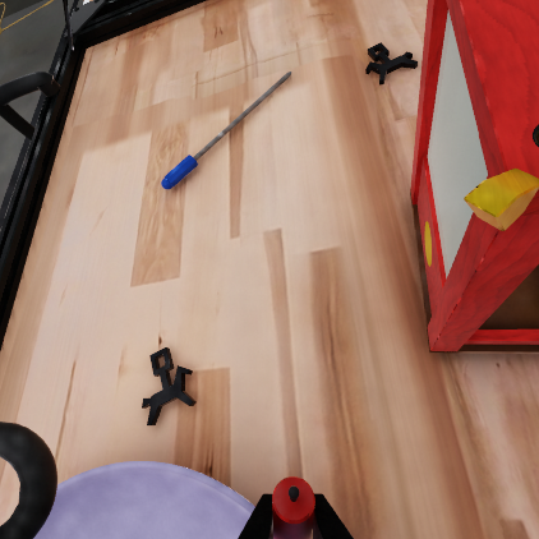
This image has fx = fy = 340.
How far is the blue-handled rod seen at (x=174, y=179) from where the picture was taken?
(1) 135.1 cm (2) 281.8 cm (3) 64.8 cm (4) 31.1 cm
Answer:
4
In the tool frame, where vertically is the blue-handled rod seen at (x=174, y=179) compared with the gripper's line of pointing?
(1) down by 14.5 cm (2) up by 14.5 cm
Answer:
2
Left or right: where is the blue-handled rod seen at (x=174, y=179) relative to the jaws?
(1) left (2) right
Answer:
1
